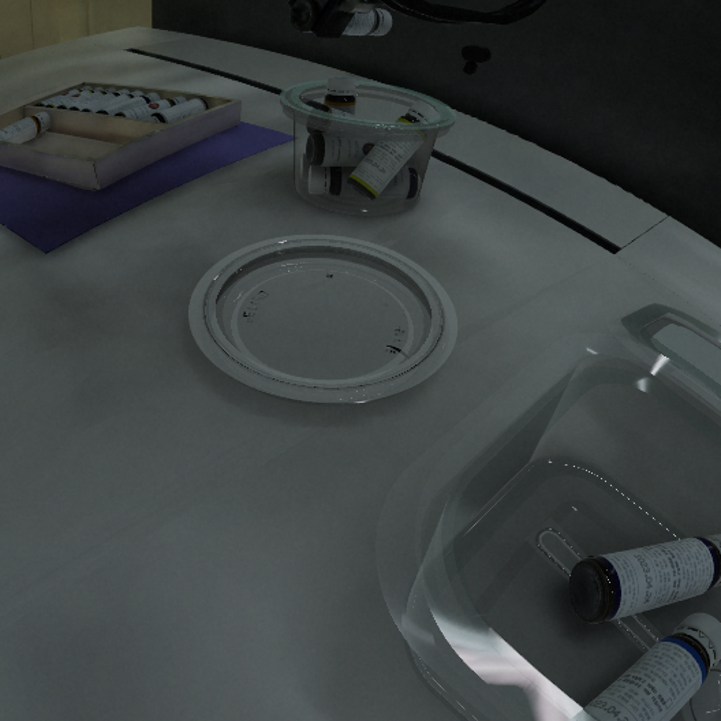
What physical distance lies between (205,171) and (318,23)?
0.15m

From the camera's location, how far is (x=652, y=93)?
45.7 centimetres

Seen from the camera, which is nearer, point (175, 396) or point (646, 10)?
point (175, 396)

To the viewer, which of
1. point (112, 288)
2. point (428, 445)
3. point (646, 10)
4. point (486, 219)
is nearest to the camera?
point (428, 445)

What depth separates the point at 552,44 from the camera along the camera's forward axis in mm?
511

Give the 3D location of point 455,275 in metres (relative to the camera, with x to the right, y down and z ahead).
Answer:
(0.058, -0.053, 0.320)

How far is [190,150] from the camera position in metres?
0.42

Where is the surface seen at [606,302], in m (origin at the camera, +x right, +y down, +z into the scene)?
(0.163, -0.042, 0.325)

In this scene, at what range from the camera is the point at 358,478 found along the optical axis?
204 mm

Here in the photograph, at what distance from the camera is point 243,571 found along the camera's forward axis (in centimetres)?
17.0

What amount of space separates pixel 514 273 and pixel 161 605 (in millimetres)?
280

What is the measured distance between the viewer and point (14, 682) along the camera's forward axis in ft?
0.41

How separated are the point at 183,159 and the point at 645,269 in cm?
38.6

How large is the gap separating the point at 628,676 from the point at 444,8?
0.24 m

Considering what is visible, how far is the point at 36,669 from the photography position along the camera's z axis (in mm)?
131

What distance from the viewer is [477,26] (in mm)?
565

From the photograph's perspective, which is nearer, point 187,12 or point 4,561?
point 4,561
